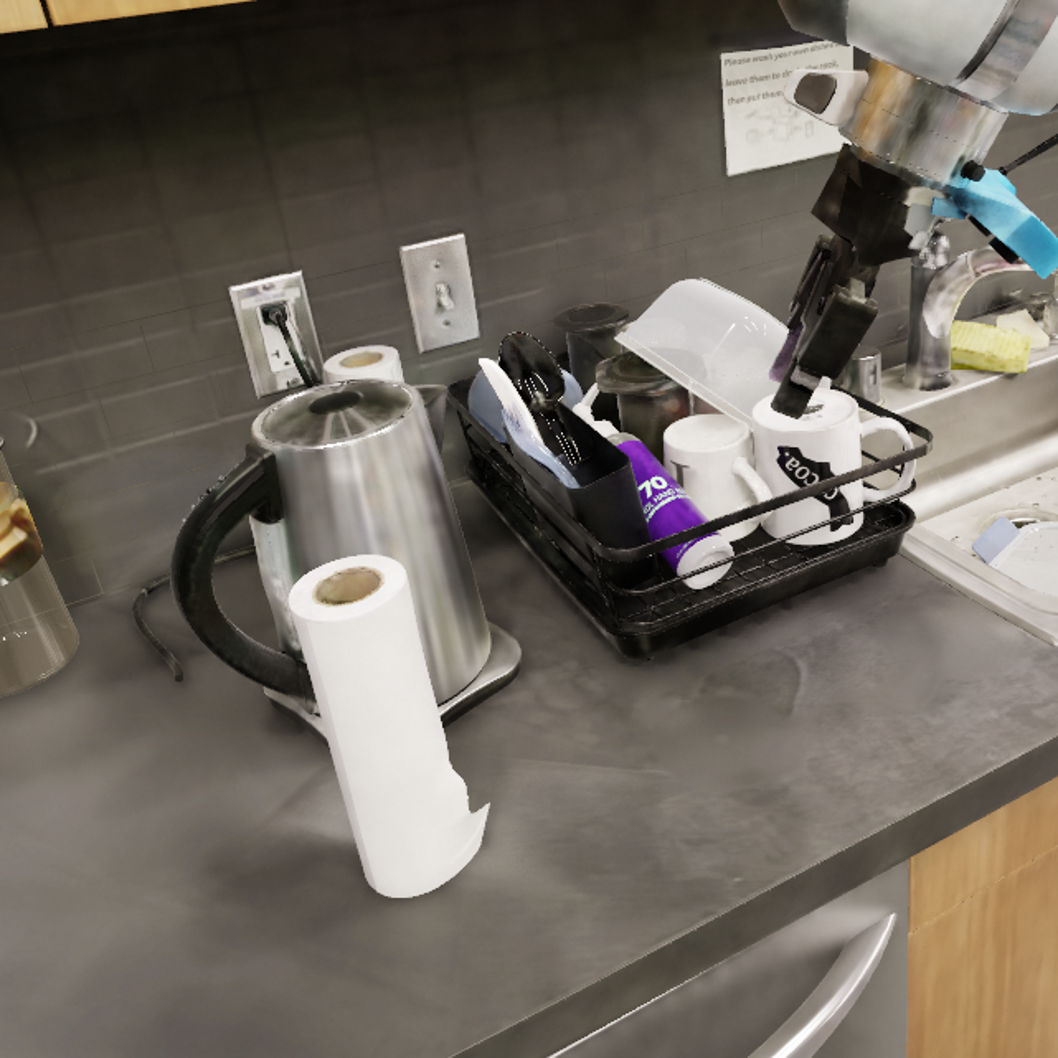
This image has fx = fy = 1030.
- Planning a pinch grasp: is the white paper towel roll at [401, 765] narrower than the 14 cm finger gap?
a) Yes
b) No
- a)
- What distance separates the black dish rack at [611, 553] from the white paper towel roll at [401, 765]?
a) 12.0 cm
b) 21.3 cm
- b)
